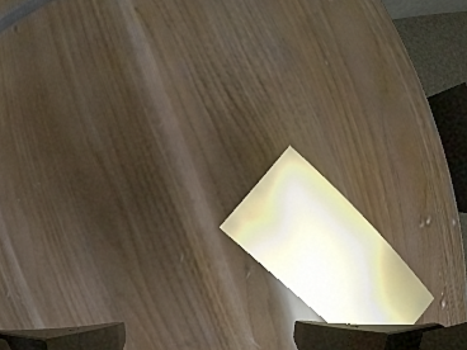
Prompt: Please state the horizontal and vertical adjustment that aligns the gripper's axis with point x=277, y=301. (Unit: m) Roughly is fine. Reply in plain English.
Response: Move the gripper 0.06 meters right and 0.02 meters down.

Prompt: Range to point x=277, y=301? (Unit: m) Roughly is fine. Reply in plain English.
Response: Roughly 0.24 meters.

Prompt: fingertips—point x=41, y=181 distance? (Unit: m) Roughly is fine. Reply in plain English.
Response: It's 0.19 meters.

